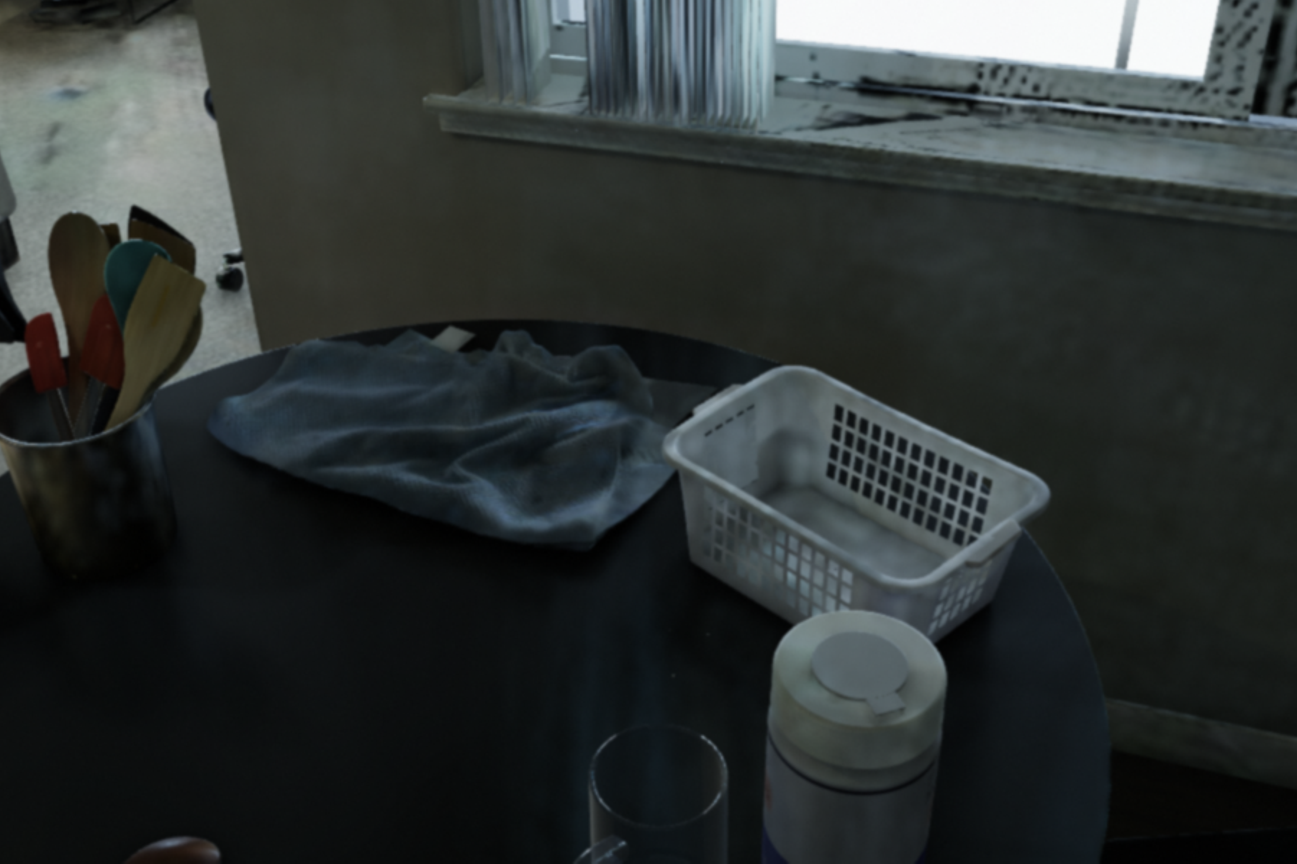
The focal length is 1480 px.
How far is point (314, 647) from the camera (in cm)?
124.3
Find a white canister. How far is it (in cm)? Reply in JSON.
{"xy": [864, 808], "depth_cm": 90.7}
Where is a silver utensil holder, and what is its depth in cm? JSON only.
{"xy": [115, 480], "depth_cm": 126.7}
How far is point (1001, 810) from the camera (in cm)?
108.1
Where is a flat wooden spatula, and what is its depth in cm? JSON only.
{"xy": [169, 290], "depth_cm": 123.3}
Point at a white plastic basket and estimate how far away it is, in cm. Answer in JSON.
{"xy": [904, 570], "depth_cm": 129.9}
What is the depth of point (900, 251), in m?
1.804
